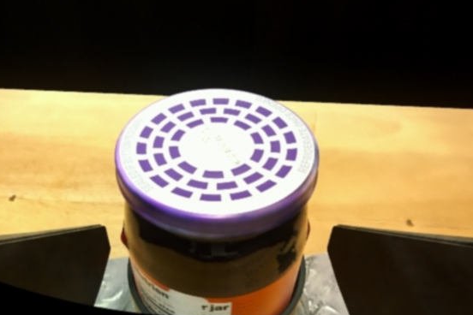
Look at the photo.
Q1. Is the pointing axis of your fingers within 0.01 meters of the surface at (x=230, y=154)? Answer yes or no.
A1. no

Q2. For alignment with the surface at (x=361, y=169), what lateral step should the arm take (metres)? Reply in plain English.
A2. Probably 0.119 meters right.

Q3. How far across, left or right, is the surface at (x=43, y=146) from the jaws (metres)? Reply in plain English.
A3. 0.148 meters left, roughly.

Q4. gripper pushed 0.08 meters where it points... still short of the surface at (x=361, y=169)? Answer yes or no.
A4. yes

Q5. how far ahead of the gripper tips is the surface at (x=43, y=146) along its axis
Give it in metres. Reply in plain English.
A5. Roughly 0.191 meters.

